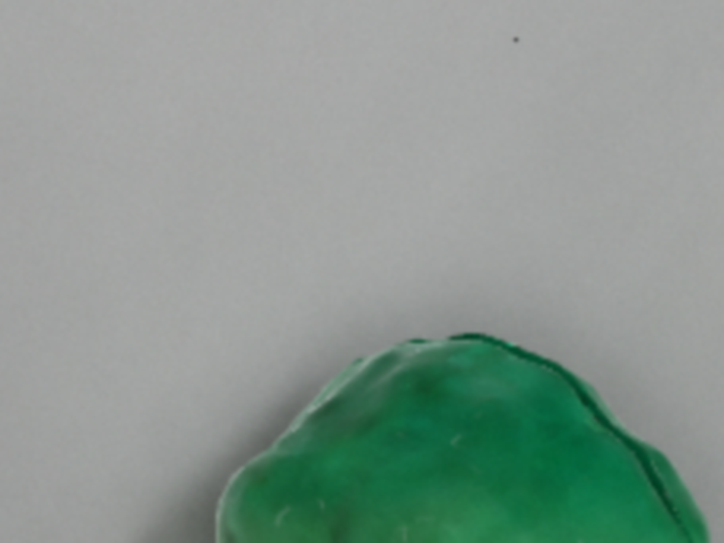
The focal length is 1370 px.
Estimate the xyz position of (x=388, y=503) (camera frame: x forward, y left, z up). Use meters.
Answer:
(0.143, -0.003, -0.024)

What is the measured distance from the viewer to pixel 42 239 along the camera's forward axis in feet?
0.65

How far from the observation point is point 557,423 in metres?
0.15

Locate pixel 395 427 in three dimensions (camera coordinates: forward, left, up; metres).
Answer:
(0.151, -0.004, -0.017)

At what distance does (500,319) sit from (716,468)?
0.120ft

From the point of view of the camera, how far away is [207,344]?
7.68 inches

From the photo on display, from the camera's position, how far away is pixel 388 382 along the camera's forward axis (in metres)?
0.16

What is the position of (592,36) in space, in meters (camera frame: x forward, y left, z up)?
(0.203, -0.034, 0.035)

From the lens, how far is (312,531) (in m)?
0.15

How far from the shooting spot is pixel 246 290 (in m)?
0.20

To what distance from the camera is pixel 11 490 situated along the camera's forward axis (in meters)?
0.19

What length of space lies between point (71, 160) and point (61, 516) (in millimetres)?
51

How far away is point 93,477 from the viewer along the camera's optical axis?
192 millimetres

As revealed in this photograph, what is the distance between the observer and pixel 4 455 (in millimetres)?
192

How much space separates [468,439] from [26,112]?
0.298 feet
